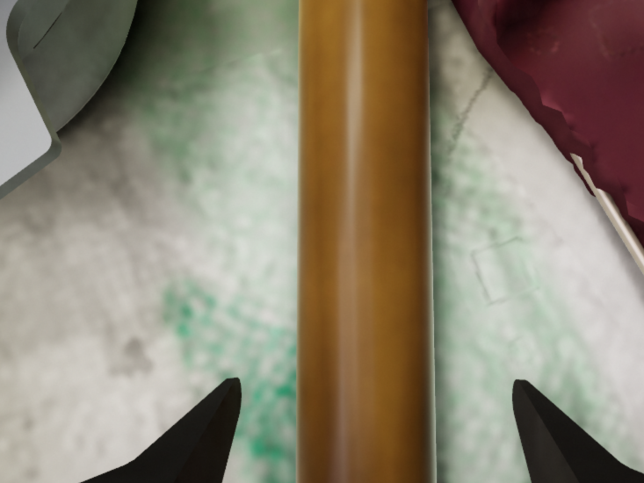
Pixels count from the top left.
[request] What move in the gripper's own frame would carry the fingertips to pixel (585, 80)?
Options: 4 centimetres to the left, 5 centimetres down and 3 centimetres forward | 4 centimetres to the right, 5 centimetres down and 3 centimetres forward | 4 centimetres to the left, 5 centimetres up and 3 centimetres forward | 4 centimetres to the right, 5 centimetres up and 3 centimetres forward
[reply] 4 centimetres to the right, 5 centimetres up and 3 centimetres forward
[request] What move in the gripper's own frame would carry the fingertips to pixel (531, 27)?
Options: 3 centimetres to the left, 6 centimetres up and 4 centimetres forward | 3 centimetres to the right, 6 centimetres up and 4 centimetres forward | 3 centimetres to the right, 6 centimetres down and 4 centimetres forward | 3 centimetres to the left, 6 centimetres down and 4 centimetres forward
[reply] 3 centimetres to the right, 6 centimetres up and 4 centimetres forward
